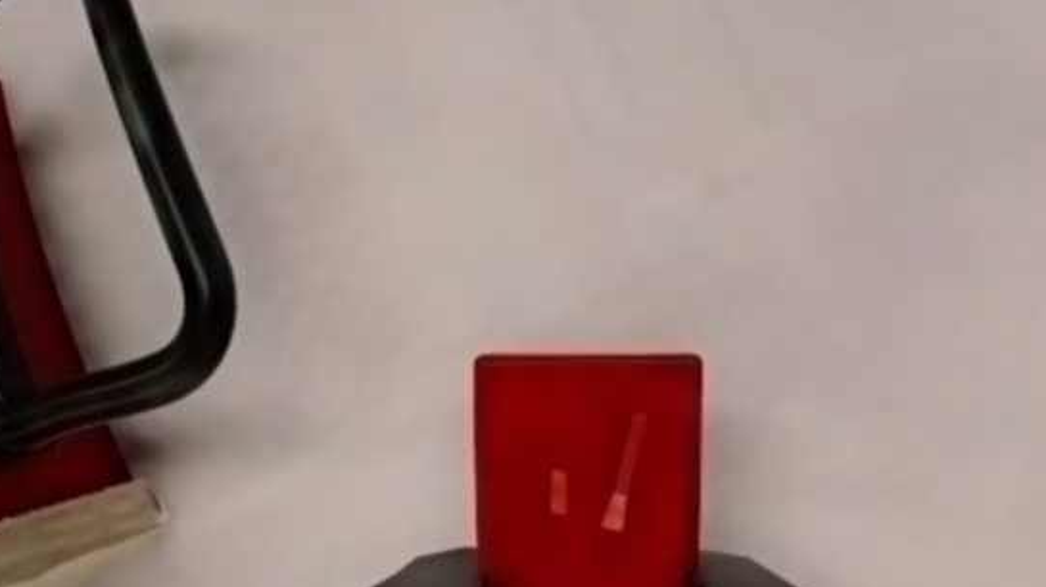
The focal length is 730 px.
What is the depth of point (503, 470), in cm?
9.2
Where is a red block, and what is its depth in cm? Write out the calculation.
Position in the image: (595, 453)
Endpoints: (476, 540), (698, 540)
Span in the image = 698 − 476 = 222 px
Actual span ≈ 2.9 cm
Distance from the camera = focal length × actual span / span in the image = 730 × 2.9 / 222 = 9.5 cm
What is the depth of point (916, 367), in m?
0.14
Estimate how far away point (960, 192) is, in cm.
14.1
